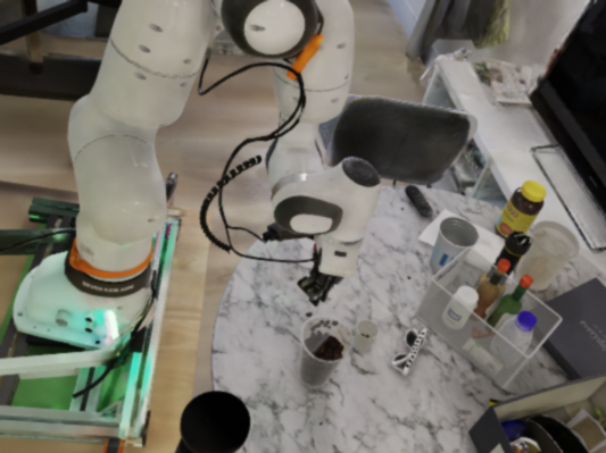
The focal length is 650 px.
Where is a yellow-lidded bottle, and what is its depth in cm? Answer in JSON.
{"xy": [520, 221], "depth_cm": 161.2}
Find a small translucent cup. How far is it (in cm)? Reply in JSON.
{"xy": [367, 333], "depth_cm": 134.6}
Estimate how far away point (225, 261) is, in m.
2.33
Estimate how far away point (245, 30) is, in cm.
70.7
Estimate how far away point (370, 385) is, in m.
1.28
